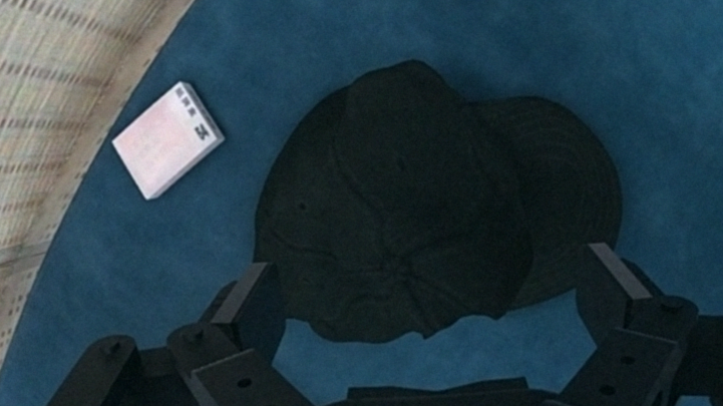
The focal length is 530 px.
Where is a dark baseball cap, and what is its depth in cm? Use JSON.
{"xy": [400, 189], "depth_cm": 24.1}
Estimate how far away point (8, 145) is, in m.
0.432
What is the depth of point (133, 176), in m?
0.350
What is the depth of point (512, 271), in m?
0.242
